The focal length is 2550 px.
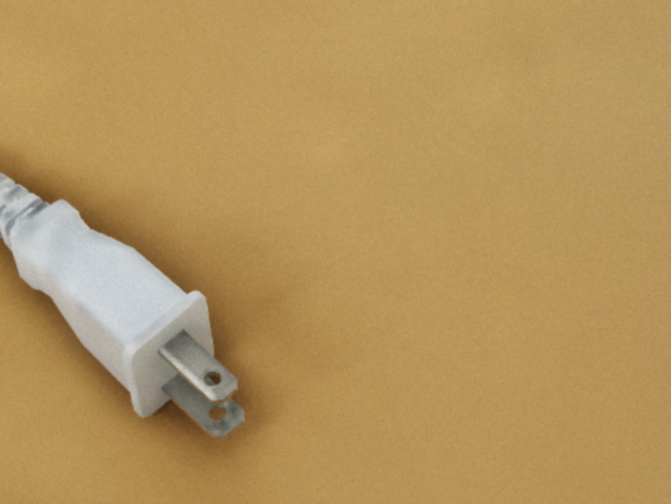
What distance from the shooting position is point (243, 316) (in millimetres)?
497

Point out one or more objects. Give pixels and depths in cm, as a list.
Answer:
- white plug (74, 260): 47.9 cm

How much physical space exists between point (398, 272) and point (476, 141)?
1.34 inches

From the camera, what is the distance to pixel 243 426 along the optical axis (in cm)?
48.6

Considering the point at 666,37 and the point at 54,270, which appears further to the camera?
the point at 666,37

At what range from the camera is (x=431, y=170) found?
513 millimetres

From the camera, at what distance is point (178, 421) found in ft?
1.60

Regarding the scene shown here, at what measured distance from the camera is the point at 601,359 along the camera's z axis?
496 millimetres

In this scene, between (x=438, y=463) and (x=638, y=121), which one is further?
(x=638, y=121)

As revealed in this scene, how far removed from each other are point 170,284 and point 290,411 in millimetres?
36

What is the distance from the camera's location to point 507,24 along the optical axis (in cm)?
52.9

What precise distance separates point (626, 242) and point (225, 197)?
8.0 centimetres

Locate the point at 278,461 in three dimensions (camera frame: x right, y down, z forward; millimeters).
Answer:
(-11, 40, 483)

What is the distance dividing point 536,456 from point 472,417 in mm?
14

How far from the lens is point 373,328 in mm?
497

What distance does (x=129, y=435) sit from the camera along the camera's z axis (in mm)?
485

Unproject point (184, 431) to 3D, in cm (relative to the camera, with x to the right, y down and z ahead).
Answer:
(-2.9, 3.4, 48.5)
